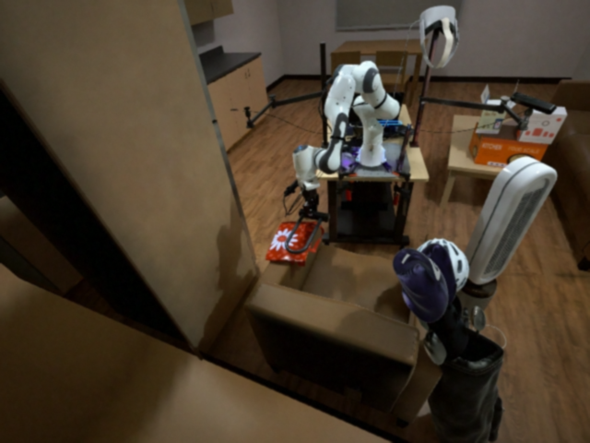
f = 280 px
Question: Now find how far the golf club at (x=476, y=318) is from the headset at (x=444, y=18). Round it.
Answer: 5 ft.

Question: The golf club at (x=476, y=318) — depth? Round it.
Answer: 3 ft.

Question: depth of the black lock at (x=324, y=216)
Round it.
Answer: 5 ft.

